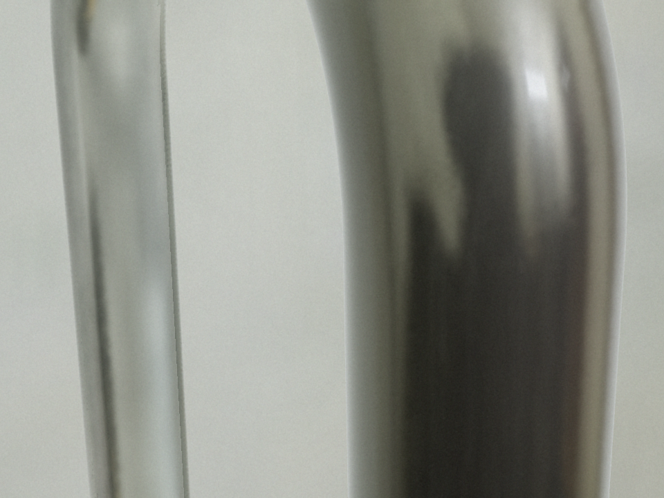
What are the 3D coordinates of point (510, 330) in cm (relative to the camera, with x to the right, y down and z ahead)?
(1.1, 0.5, 6.1)

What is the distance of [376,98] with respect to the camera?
6.1 centimetres

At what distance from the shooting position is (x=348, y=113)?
0.064 metres

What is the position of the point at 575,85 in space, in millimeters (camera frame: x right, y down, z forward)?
(14, -10, 60)

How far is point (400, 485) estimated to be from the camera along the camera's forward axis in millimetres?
67

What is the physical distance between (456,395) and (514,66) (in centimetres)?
2.0

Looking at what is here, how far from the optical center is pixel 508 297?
0.199ft

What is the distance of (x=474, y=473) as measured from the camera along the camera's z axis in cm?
6.4

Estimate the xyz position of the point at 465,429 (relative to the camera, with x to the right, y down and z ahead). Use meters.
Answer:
(0.008, 0.011, 0.063)

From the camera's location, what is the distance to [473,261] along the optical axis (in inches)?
2.37

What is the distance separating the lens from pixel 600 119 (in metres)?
0.061

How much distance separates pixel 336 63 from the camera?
0.064m

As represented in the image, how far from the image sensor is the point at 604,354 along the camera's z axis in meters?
0.065

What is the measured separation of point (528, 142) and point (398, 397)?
1.8 cm
